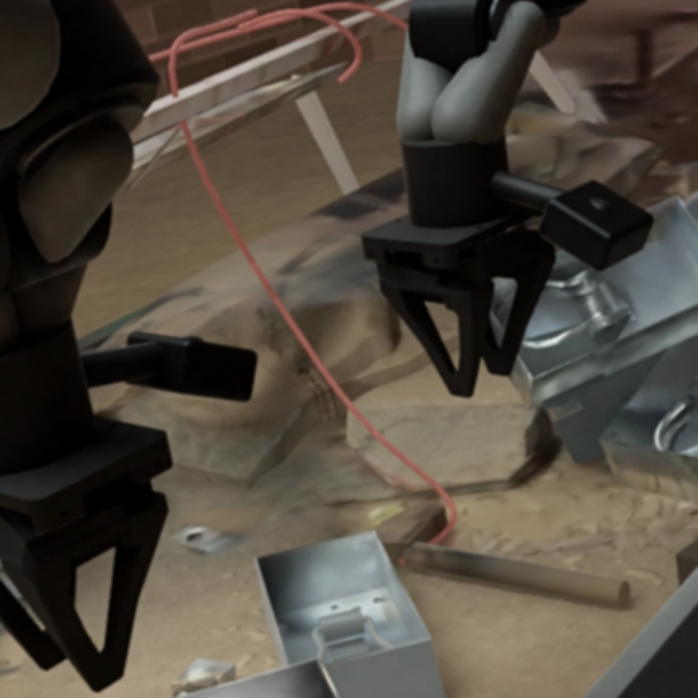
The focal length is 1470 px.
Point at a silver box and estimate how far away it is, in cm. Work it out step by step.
Pixel: (339, 624)
Edges: (276, 650), (419, 615)
Apparent size = √((419 − 276)² + (650 − 615)²) = 147 px
Real size ≈ 10.2 cm
Depth = focal length × real size ÷ apparent size = 1470 × 10.2 ÷ 147 = 102.0 cm
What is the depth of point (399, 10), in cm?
133.2
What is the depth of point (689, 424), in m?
1.264
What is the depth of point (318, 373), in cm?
138.4
